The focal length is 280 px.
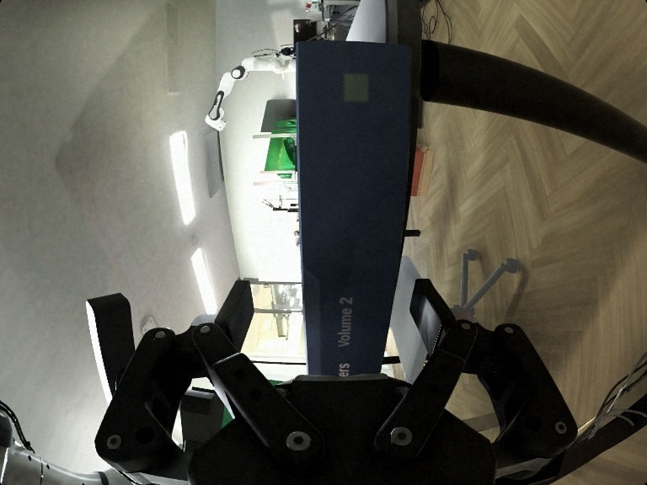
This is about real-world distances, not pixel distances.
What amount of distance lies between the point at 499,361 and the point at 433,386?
4.6 centimetres

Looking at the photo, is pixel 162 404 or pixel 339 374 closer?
pixel 162 404

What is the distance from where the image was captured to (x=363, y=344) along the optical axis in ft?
0.426

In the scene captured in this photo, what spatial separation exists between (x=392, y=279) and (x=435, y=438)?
0.226 feet

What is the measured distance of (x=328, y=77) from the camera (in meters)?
0.084

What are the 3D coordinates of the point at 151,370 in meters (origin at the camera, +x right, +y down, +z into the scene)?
(-0.057, 0.042, 0.073)

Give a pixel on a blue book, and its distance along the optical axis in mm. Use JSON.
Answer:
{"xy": [339, 169], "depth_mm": 97}

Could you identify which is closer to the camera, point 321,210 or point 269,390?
point 269,390

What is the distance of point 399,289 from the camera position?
1.215m

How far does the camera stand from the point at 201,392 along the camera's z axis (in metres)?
0.208

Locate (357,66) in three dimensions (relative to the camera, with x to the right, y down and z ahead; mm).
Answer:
(12, -61, 82)

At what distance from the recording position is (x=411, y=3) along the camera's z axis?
0.099 m

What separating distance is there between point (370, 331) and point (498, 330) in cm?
5.9

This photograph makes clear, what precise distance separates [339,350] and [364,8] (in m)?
0.242

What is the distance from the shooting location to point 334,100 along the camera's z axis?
0.087 m

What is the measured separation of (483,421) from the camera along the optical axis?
0.219 meters

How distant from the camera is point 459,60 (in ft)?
0.392

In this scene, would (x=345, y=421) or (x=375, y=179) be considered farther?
(x=375, y=179)
